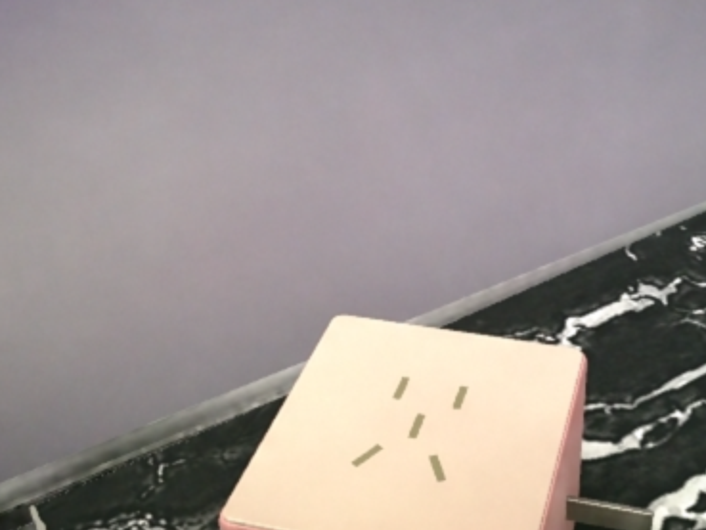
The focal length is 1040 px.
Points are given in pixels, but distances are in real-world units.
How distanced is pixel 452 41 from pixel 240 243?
0.095m

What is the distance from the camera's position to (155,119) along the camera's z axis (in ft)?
0.979

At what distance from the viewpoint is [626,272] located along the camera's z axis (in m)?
0.324

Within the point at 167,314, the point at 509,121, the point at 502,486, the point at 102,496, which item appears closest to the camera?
the point at 502,486

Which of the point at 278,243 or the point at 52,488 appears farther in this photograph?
the point at 278,243

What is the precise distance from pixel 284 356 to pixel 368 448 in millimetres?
168

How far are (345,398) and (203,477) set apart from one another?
0.071m

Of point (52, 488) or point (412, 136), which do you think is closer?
point (52, 488)

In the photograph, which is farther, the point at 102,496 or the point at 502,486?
the point at 102,496

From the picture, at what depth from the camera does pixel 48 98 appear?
0.920ft

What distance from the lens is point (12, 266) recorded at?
29.9 centimetres

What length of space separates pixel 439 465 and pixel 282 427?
1.31 inches

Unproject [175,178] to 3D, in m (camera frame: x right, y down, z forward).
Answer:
(-0.052, -0.025, 0.311)

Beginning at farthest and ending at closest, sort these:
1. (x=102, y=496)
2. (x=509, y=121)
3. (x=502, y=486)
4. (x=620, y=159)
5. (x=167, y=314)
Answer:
(x=620, y=159) → (x=509, y=121) → (x=167, y=314) → (x=102, y=496) → (x=502, y=486)

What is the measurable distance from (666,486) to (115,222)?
170 millimetres

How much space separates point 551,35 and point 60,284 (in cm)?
18.2

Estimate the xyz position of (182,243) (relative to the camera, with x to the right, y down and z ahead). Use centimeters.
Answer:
(-5.2, -0.6, 32.3)

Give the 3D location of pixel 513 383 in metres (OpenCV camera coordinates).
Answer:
(0.033, 0.025, 0.213)

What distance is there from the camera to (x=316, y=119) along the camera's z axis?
32.5cm

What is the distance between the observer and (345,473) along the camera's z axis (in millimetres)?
196

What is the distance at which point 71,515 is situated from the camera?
262 millimetres

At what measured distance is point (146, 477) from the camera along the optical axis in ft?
0.886

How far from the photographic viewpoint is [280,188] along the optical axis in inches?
13.04
